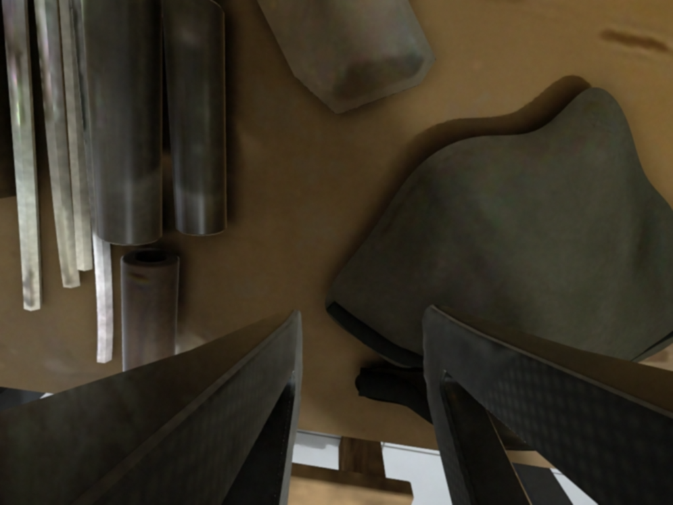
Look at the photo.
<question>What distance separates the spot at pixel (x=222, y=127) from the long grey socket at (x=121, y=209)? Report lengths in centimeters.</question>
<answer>Somewhere around 4.3 centimetres.</answer>
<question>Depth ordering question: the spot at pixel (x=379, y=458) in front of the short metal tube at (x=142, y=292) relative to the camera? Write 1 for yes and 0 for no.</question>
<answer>0</answer>
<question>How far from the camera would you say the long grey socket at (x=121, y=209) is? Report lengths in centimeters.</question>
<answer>Depth: 10.7 centimetres.</answer>
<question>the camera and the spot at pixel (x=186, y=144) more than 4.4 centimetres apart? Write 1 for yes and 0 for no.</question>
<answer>1</answer>
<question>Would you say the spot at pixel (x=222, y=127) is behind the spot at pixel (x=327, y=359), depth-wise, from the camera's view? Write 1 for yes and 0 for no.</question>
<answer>0</answer>
